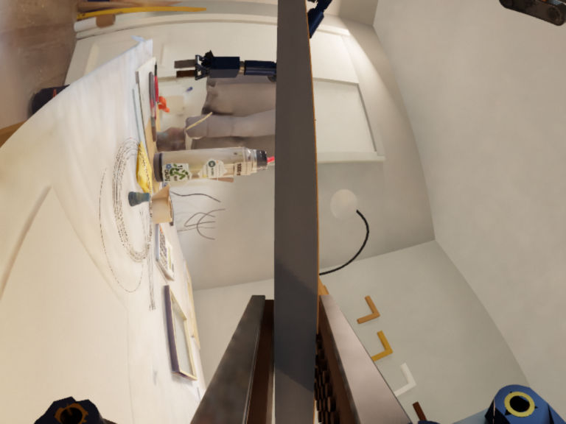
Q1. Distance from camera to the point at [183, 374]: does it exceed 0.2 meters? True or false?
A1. true

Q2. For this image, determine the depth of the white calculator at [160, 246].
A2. 0.565 meters

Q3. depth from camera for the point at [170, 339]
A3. 0.479 meters

